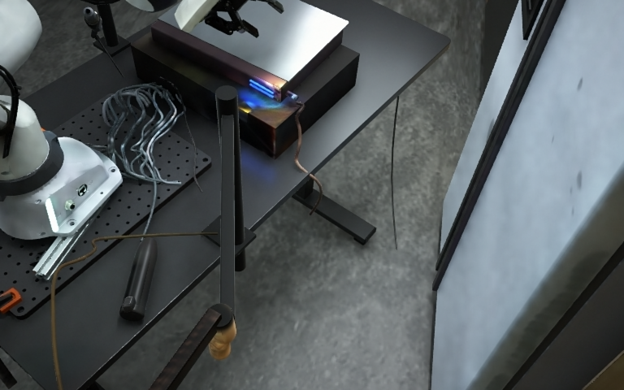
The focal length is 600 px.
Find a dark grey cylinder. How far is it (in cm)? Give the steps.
Position in the image: (134, 289)
Edge pixels: (129, 276), (151, 282)
Apparent size = sqrt((151 - 129)^2 + (282 - 276)^2) = 23 px
Actual size ≈ 3.8 cm
Distance = focal length * actual size / apparent size = 600 * 3.8 / 23 = 99.1 cm
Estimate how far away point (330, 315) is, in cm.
191.2
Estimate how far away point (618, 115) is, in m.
0.746
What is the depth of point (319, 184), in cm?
124.7
